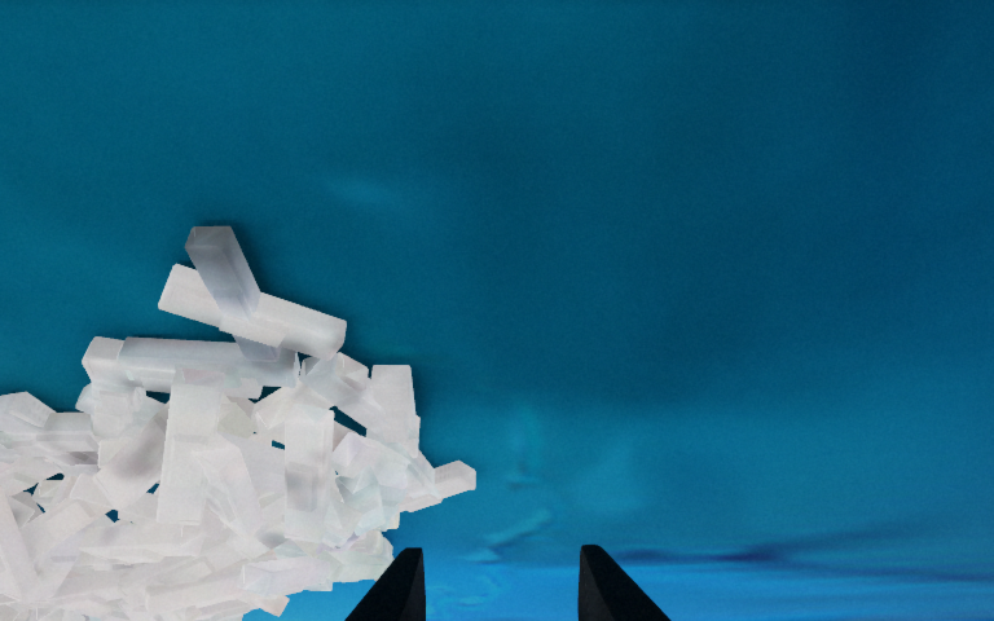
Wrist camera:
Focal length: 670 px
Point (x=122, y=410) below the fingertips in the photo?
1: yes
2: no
2
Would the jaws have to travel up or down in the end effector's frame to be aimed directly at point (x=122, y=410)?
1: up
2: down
1
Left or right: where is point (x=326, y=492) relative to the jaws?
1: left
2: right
1
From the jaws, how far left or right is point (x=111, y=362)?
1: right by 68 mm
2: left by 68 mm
2
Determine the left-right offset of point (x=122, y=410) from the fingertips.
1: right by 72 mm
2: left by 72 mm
2
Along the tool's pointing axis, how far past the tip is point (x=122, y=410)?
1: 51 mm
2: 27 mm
2
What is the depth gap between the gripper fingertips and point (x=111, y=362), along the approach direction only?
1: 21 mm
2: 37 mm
1
